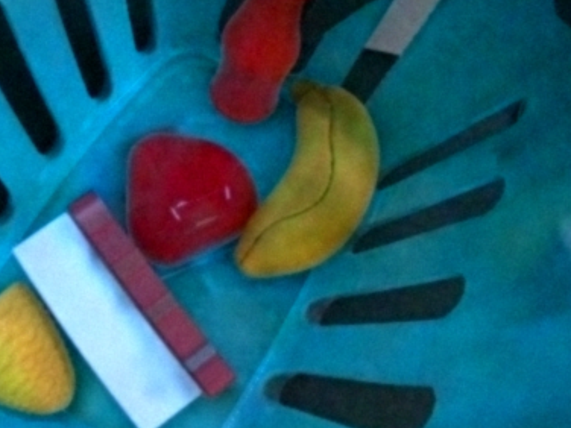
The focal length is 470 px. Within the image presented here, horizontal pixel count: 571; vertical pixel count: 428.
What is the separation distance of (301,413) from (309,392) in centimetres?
3.6

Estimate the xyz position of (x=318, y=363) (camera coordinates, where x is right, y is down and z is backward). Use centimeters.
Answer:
(1.1, 4.9, -14.8)

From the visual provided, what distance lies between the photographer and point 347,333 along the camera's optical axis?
0.146 metres

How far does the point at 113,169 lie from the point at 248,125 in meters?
0.061

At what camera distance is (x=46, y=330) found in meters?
0.124

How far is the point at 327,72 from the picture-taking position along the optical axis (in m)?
0.200

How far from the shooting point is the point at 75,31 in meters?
0.197

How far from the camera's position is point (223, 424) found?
154 mm

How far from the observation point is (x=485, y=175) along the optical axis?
0.437 feet

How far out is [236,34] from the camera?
158mm

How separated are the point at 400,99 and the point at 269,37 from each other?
0.220ft

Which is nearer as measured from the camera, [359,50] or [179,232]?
[179,232]

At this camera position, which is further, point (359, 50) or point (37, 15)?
point (359, 50)

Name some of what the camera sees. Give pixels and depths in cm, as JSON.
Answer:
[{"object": "red container", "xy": [248, 91], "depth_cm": 17.9}, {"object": "yellow toy food", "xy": [14, 358], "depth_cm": 11.1}, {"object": "yellow banana", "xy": [281, 242], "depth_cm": 15.7}, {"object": "red toy fruit", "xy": [170, 204], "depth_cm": 15.5}, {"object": "white rectangular block", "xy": [132, 358], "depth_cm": 12.3}]

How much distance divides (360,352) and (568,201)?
0.072 metres

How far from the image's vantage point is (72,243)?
0.423 feet

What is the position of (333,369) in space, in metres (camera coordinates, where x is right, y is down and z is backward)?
(0.015, 0.047, -0.138)
